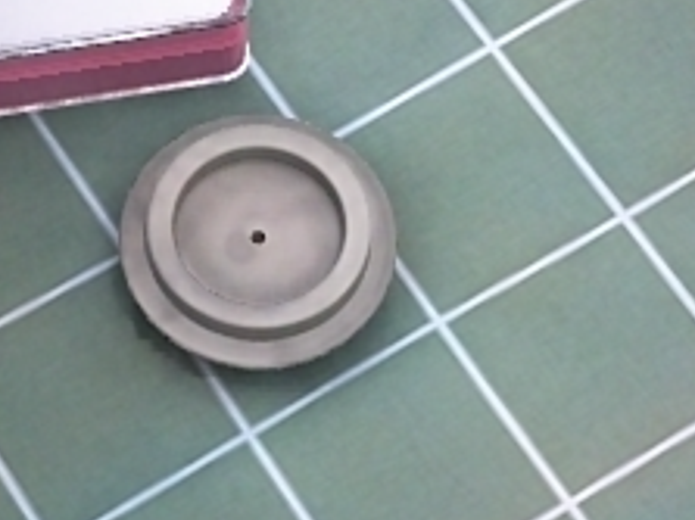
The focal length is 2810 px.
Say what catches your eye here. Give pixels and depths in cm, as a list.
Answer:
- round kettle lid (250, 203): 61.3 cm

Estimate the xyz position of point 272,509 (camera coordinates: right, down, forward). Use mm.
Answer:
(-16, 53, 597)

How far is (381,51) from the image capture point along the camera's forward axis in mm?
644

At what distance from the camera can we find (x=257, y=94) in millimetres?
638

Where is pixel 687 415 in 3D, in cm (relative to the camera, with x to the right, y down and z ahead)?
(7.3, 3.3, 61.2)

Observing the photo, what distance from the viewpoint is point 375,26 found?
2.123 ft

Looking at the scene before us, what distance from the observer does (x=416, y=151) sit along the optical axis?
63.4 centimetres

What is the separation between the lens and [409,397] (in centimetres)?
61.0

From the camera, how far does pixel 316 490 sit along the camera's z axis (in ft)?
1.97

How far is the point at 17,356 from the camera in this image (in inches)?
23.94

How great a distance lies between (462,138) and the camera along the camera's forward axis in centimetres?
63.6
